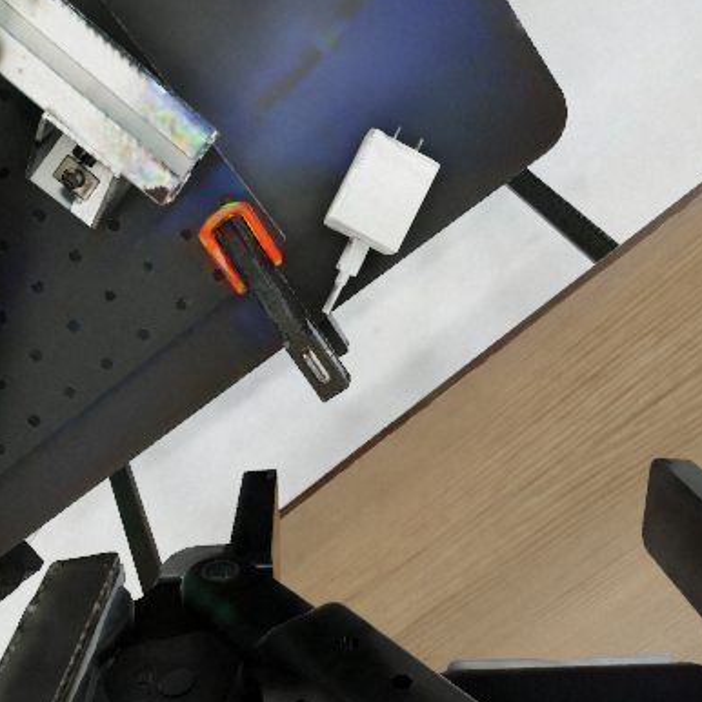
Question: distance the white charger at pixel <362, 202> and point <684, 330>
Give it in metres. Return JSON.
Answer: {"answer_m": 0.203}

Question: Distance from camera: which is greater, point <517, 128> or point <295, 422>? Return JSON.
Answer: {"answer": "point <295, 422>"}

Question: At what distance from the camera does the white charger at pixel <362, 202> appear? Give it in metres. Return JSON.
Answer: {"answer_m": 0.366}

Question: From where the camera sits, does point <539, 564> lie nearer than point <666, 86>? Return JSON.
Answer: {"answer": true}

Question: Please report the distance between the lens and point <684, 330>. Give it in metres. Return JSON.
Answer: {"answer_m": 0.431}

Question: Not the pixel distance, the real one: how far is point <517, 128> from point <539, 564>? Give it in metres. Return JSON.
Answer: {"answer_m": 0.256}

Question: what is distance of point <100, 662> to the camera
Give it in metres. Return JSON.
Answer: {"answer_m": 0.097}

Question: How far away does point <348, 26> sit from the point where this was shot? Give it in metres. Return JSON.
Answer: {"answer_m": 0.375}

